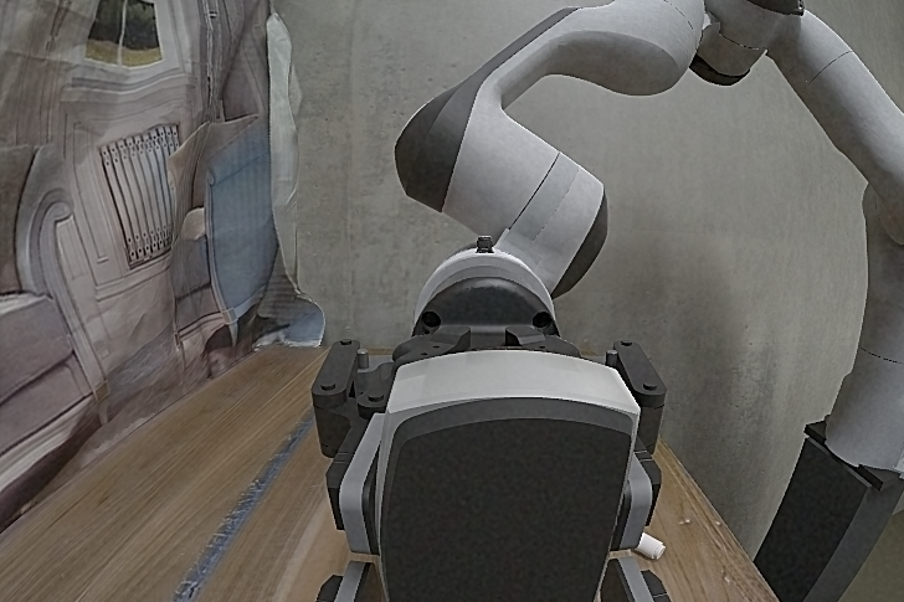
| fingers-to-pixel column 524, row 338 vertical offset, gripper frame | 0.06 metres up |
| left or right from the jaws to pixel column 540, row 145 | right |
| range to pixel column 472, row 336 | 0.19 metres |
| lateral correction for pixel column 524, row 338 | right |
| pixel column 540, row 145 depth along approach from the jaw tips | 0.22 metres |
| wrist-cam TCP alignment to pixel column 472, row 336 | 0.01 metres to the left and 0.05 metres up |
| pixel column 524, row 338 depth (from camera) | 0.16 metres |
